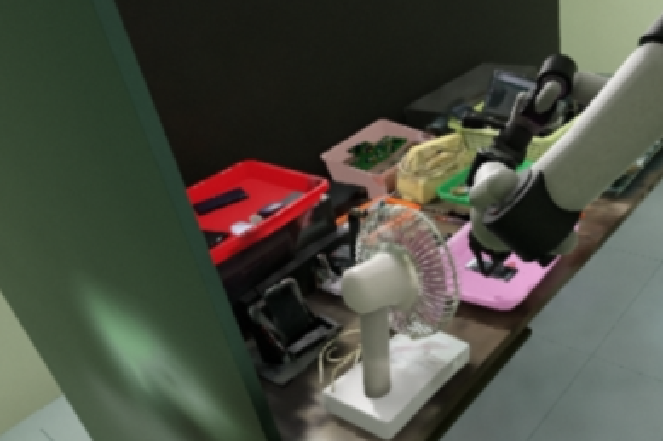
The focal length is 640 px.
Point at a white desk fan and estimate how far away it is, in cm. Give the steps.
Position in the image: (382, 409)
Endpoints: (384, 439), (423, 213)
Span in pixels = sqrt((423 - 384)^2 + (439 - 213)^2) = 229 px
Actual span: about 33.0 cm
Depth = focal length * actual span / span in pixels = 640 * 33.0 / 229 = 92.2 cm
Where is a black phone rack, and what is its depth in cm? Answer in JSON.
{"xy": [263, 355], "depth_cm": 107.4}
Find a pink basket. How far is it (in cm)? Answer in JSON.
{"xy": [346, 171], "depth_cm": 156.3}
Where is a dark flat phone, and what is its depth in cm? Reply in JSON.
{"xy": [217, 200], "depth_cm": 125.6}
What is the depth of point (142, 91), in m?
0.60
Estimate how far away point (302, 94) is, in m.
1.54
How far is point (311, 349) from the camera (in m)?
1.05
